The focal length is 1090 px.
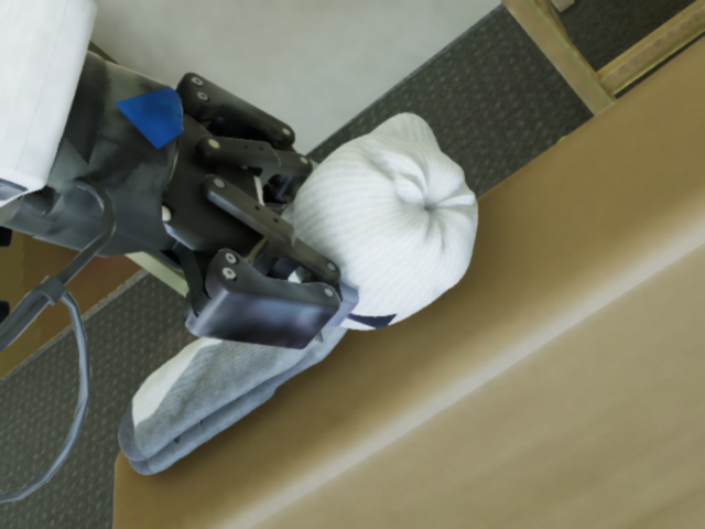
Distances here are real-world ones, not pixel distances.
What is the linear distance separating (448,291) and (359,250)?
8.1 centimetres

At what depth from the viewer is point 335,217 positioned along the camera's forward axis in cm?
45.5

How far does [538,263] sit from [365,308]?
0.081 metres

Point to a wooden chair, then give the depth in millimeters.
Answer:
(549, 39), 1315 millimeters

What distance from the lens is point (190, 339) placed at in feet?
6.625

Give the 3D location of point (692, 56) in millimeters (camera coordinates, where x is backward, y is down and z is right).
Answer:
(-492, -94, 153)

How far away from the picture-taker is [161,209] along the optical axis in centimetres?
41.3

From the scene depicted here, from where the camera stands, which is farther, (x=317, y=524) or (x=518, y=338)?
(x=317, y=524)

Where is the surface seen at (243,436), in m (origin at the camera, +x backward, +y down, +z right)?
(-0.557, 0.088, -0.055)

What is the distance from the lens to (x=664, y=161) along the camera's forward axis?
47.0cm

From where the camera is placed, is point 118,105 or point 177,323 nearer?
point 118,105

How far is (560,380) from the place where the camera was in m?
0.490

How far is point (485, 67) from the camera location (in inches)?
73.62

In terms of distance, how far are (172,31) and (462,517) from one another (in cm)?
150.1

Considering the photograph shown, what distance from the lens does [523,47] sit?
182.7cm

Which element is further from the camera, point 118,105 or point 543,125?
point 543,125

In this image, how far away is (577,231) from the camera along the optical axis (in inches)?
18.98

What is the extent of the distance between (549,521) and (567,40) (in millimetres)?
897
